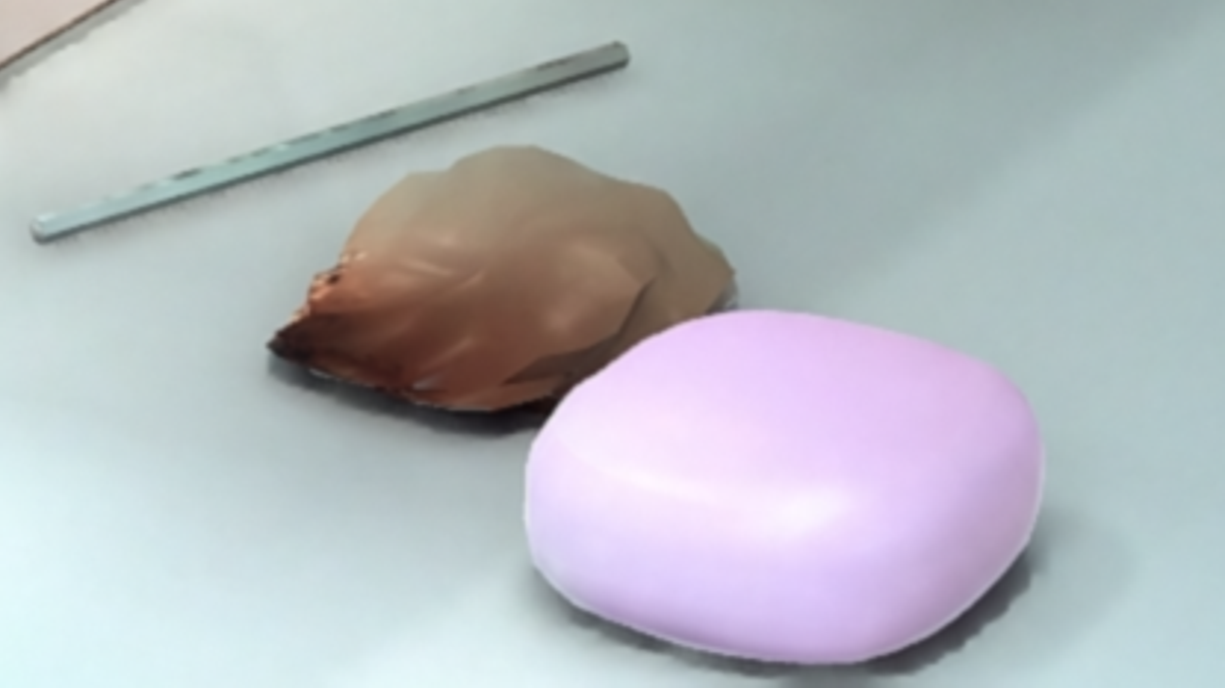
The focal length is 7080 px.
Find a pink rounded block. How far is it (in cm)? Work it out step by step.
Pixel: (795, 530)
Endpoints: (531, 445), (1032, 528)
Apparent size = √((1032 - 531)² + (528 - 445)²) = 508 px
Physical size ≈ 8.0 cm
Depth = focal length × physical size / apparent size = 7080 × 8.0 / 508 = 111.5 cm
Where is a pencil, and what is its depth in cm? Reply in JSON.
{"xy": [152, 202], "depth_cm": 127.7}
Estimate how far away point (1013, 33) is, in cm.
136.2
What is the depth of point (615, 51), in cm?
134.2
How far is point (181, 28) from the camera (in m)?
1.367
